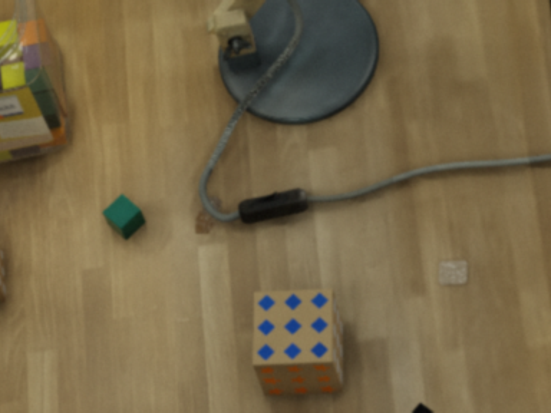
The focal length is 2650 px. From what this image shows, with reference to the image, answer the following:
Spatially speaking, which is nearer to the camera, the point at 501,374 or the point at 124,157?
the point at 501,374

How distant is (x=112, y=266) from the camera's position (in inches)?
94.21

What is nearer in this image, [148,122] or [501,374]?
[501,374]

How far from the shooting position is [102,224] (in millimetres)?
2414

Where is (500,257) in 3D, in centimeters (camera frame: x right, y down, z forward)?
(19.8, 4.5, 234.0)

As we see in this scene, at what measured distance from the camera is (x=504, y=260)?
2338 millimetres

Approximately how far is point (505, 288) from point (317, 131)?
0.238 m

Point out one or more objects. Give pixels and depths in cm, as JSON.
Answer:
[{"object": "large patterned cube", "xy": [303, 354], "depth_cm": 224.8}, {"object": "black power cord switch", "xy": [250, 211], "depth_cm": 237.3}]

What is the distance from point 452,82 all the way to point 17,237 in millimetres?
422

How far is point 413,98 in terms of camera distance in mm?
2425

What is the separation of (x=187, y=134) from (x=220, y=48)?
0.090 m

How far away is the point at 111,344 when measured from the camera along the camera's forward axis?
2.357 m

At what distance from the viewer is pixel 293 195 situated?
2.376 meters

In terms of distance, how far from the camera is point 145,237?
2401 mm

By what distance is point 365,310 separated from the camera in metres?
2.336

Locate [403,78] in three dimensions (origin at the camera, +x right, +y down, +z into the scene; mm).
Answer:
(118, -118, 2436)

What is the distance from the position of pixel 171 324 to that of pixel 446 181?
279mm
